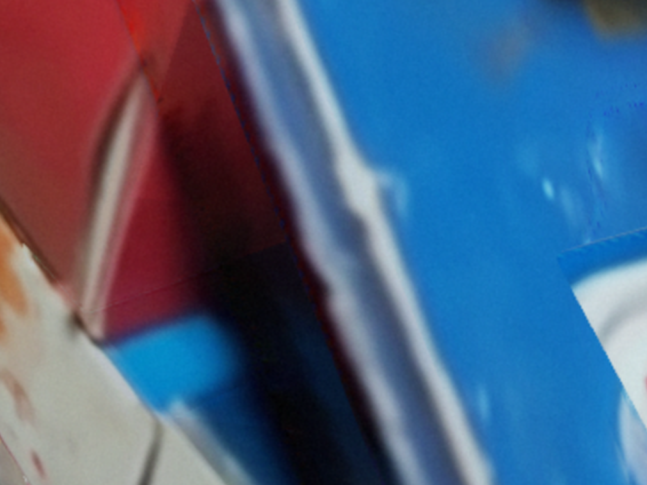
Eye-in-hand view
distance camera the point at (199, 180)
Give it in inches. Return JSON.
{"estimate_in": 5.3}
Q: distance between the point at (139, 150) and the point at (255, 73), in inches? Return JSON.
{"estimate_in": 1.4}
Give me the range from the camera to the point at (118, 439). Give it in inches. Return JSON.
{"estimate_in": 5.8}
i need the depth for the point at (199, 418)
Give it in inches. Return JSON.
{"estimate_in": 5.2}
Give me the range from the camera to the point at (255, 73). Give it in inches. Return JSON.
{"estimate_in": 3.5}
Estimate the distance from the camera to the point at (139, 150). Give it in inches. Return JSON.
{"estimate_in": 4.7}
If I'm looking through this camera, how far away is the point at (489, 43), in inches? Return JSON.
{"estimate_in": 4.4}
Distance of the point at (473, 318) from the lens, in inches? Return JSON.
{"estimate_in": 3.5}
